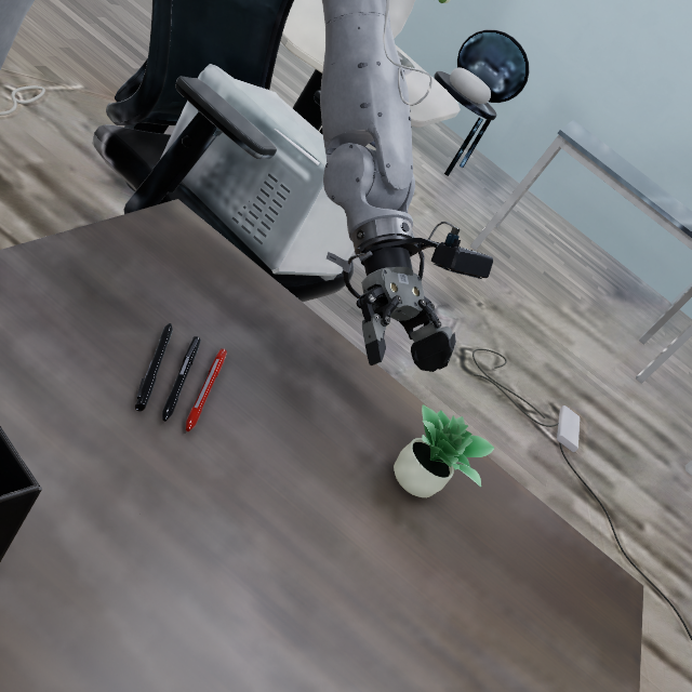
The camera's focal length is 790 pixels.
Depth estimate for the green plant seen at (442,452), please. Roughly is fine.
Answer: 0.85 m.
So how far away from us is the red pen seen at (218,361) in this picture? Roughly is fine.
Answer: Roughly 0.85 m from the viewpoint.
Who is nearer to the camera, the spot at pixel (271,681) or the black pen seen at (167,408)?
Answer: The spot at pixel (271,681), I think.
